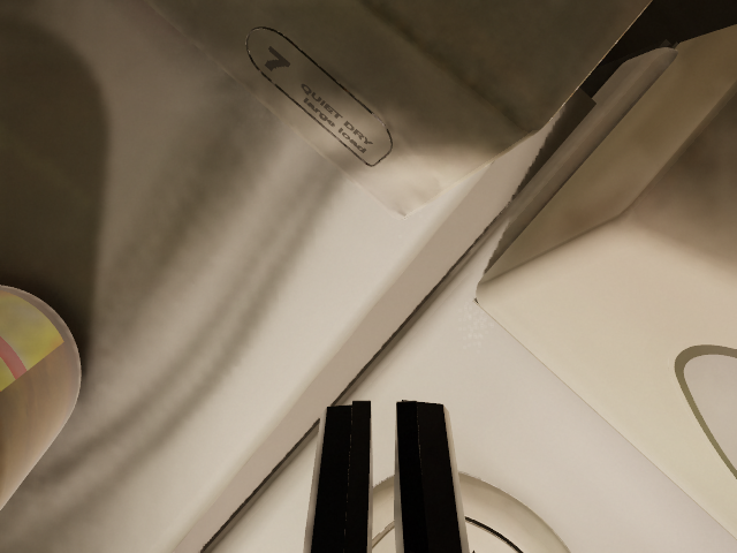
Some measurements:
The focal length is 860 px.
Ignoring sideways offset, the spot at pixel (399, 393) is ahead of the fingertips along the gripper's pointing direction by seventeen centimetres.
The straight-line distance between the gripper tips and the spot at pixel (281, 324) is twenty-one centimetres.
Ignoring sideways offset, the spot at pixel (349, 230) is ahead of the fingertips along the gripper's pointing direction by twenty centimetres.
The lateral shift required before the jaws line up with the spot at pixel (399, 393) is one centimetre right.
